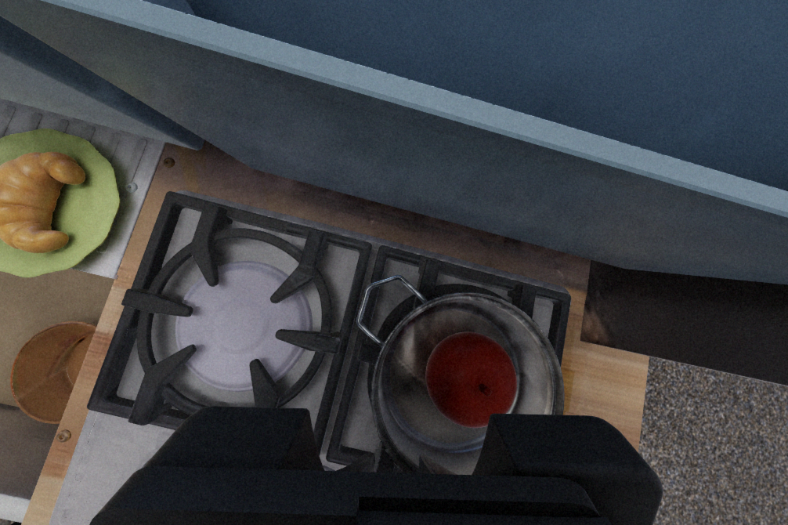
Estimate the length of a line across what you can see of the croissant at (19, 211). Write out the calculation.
Physical size ≈ 6.0 cm
Opposite edges: (10, 246), (36, 152)
Size in pixels = √((36 − 10)² + (246 − 152)²) = 98 px
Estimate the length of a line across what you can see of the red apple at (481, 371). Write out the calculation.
Physical size ≈ 4.5 cm
Opposite edges: (433, 403), (508, 354)
Size in pixels = √((508 − 433)² + (403 − 354)²) = 90 px
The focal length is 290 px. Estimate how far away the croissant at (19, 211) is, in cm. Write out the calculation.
Depth = focal length × physical size ÷ size in pixels = 290 × 6.0 ÷ 98 = 17.8 cm
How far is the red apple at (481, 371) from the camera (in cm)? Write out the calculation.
Depth = focal length × physical size ÷ size in pixels = 290 × 4.5 ÷ 90 = 14.5 cm
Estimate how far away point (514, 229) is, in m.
0.14
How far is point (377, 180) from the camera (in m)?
0.11
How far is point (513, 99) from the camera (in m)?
0.10
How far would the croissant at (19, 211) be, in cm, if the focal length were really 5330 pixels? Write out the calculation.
Depth = focal length × physical size ÷ size in pixels = 5330 × 6.0 ÷ 98 = 326.3 cm
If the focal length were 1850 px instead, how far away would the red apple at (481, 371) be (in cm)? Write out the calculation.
Depth = focal length × physical size ÷ size in pixels = 1850 × 4.5 ÷ 90 = 92.5 cm
